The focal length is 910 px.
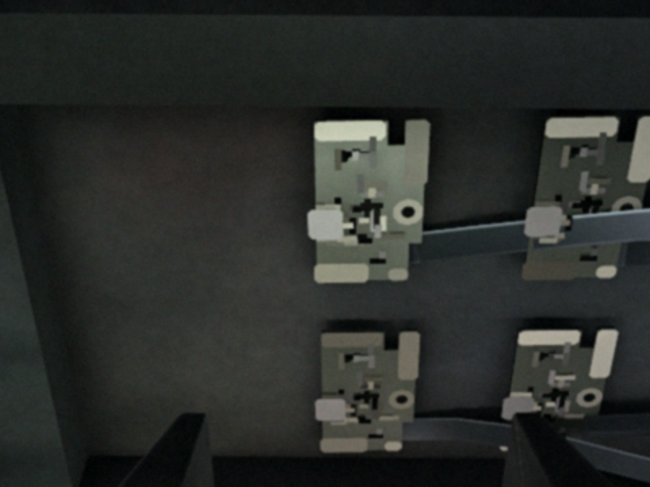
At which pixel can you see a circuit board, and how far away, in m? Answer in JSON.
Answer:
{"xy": [370, 215], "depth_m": 0.176}

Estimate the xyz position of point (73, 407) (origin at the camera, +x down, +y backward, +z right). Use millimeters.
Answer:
(38, -208, -57)

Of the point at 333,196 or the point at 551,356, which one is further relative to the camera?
the point at 551,356

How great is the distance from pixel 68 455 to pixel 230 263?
0.197 feet

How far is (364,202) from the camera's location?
175 mm

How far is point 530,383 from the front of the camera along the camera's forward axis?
0.661 feet

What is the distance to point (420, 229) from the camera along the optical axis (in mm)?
179

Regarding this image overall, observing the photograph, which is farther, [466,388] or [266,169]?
[466,388]

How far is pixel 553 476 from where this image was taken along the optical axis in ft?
0.28

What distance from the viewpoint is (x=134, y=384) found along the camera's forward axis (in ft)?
0.68

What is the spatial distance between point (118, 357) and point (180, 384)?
0.61 inches

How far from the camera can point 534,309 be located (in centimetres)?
19.4

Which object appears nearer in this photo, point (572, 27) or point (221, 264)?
point (572, 27)

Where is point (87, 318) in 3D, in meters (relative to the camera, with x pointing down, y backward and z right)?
(0.016, -0.197, -0.051)

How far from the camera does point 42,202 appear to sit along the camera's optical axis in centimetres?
18.0

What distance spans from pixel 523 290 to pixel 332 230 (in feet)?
0.15

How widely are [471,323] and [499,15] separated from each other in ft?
0.25

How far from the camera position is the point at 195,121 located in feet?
0.56
